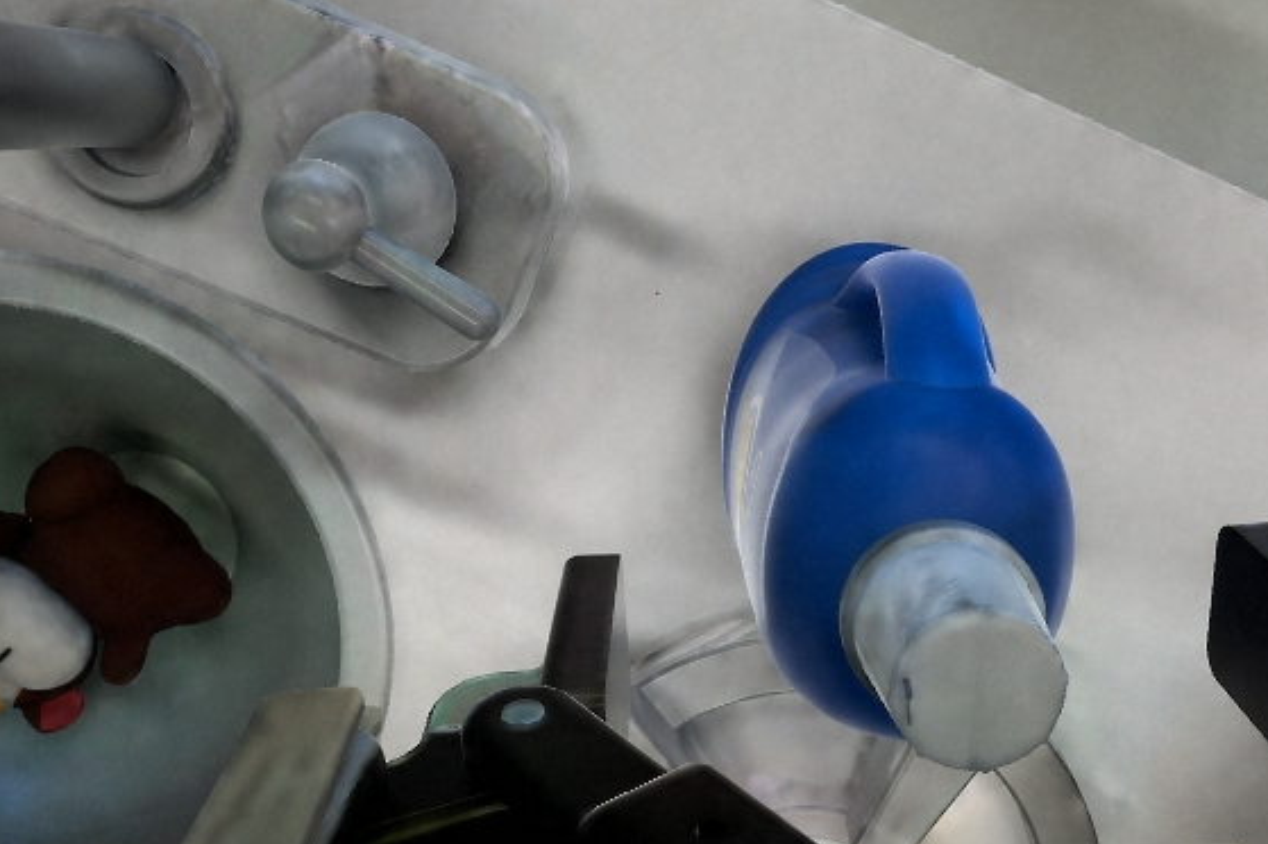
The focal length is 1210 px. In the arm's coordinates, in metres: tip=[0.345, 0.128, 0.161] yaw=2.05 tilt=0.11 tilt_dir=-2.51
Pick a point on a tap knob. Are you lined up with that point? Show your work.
Tap knob: pixel (348, 225)
Where the gripper would land: (840, 440)
Offset right in the picture ≈ -0.079 m
Offset up in the picture ≈ 0.051 m
Picture right, in the arm's axes = (cos(yaw), sin(yaw)) = (cos(2.05), sin(2.05)) = (-0.461, 0.887)
Picture up, in the arm's axes = (-sin(yaw), cos(yaw)) = (-0.887, -0.461)
Move = offset right × picture right + offset up × picture up = -0.079 × (-0.461, 0.887) + 0.051 × (-0.887, -0.461) = (-0.009, -0.094) m
Goal = tip + move = (0.345, 0.128) + (-0.009, -0.094) = (0.336, 0.034) m
Distance to move = √((-0.009)² + (-0.094)²) = 0.094 m
Lined up (within 0.02 m)? 0.094 ≥ 0.02, so no
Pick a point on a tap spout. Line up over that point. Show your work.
Tap spout: pixel (7, 112)
Where the gripper would land: (840, 440)
Offset right in the picture ≈ -0.123 m
Offset up in the picture ≈ 0.069 m
Picture right, in the arm's axes = (cos(yaw), sin(yaw)) = (cos(2.05), sin(2.05)) = (-0.461, 0.887)
Picture up, in the arm's axes = (-sin(yaw), cos(yaw)) = (-0.887, -0.461)
Move = offset right × picture right + offset up × picture up = -0.123 × (-0.461, 0.887) + 0.069 × (-0.887, -0.461) = (-0.005, -0.141) m
Goal = tip + move = (0.345, 0.128) + (-0.005, -0.141) = (0.340, -0.013) m
Distance to move = √((-0.005)² + (-0.141)²) = 0.141 m
Lined up to begin with (within 0.02 m)? 0.141 ≥ 0.02, so no
